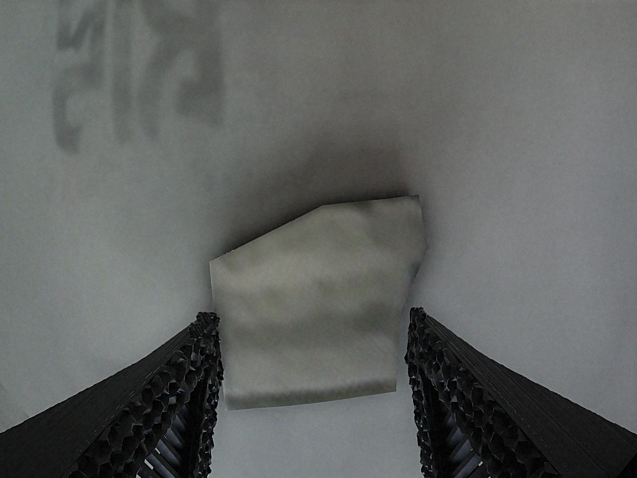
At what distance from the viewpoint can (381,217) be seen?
9.4cm

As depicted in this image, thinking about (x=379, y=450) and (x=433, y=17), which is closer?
(x=433, y=17)

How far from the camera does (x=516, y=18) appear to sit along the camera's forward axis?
0.287ft

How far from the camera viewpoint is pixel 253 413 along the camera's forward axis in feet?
0.366

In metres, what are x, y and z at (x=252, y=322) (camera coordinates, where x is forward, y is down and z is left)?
(0.097, 0.026, 0.020)

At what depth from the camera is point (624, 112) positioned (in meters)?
0.098

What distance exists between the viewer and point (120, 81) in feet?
0.317

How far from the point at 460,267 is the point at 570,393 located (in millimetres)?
107

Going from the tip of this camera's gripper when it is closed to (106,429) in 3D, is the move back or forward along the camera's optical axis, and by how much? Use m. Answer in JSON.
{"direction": "back", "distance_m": 0.062}

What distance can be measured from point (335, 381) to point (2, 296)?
0.161 meters

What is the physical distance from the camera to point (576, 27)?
87 mm

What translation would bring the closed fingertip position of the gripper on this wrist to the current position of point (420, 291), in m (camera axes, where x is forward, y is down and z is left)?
(0.007, -0.010, -0.036)

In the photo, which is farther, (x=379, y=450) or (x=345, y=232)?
(x=379, y=450)

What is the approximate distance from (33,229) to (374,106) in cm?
14.5

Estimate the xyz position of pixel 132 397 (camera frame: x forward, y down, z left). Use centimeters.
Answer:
(4.9, 3.0, 3.5)

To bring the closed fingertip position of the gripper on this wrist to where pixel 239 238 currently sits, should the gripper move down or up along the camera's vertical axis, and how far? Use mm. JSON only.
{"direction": "up", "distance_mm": 28}

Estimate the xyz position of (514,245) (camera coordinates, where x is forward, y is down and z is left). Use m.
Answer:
(0.108, 0.002, -0.073)

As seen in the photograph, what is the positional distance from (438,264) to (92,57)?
15.4cm

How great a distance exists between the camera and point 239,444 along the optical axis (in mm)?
113

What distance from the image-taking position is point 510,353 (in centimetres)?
11.4

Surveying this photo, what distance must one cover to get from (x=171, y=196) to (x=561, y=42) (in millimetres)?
162

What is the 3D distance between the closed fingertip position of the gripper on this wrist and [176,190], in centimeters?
6.4

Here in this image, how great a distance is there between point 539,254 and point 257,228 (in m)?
0.107

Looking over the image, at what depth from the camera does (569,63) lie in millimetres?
92
